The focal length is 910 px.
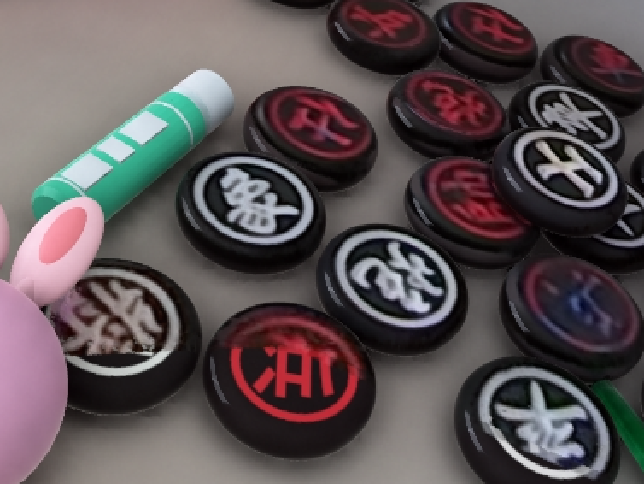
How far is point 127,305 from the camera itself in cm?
22.9

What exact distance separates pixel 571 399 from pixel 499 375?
20 mm

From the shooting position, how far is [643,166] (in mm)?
330

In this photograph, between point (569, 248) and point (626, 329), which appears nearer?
point (626, 329)

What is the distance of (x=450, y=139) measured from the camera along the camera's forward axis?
310 mm

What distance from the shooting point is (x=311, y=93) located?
308 mm

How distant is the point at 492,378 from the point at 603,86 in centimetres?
16.4

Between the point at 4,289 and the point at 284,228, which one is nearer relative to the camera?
the point at 4,289

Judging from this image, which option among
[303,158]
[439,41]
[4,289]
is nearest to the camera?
[4,289]

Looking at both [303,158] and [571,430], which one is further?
[303,158]

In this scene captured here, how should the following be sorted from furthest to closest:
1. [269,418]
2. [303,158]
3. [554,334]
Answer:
1. [303,158]
2. [554,334]
3. [269,418]

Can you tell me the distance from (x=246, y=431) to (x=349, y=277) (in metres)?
0.058

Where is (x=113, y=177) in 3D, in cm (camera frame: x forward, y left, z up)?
(25.0, 5.7, 1.8)

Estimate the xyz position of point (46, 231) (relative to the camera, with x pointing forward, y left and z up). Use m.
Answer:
(0.205, 0.062, 0.002)

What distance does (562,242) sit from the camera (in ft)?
0.971

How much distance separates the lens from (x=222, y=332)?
231mm

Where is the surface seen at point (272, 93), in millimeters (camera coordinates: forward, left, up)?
(303, 16, 49)

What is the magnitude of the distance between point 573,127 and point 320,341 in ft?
0.490

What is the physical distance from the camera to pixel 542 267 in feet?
0.913

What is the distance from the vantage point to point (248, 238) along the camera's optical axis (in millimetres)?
255

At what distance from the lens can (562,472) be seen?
22.8 cm

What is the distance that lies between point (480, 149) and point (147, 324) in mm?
141

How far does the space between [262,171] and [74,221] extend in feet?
0.262
